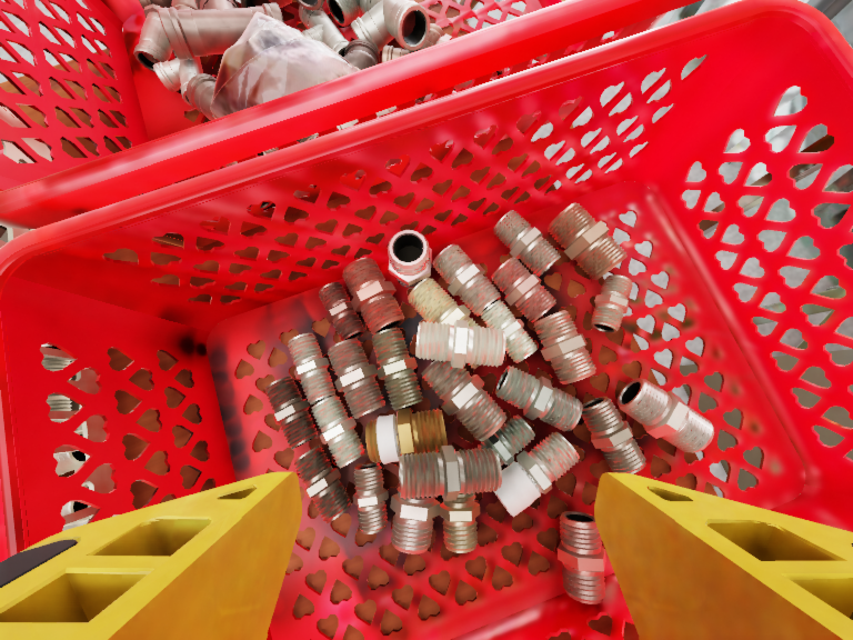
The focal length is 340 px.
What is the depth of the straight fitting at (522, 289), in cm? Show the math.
Actual size ≈ 3.5 cm
Endpoints: (499, 266), (545, 312)
Size in pixels = sqrt((545 - 499)^2 + (312 - 266)^2) = 65 px
Distance = focal length * actual size / size in pixels = 340 * 3.5 / 65 = 18.3 cm
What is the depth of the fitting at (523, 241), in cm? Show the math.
Actual size ≈ 4.0 cm
Endpoints: (500, 218), (549, 267)
Size in pixels = sqrt((549 - 500)^2 + (267 - 218)^2) = 69 px
Distance = focal length * actual size / size in pixels = 340 * 4.0 / 69 = 19.7 cm
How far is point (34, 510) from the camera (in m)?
0.109
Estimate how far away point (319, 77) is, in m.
0.192
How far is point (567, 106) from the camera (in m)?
0.217
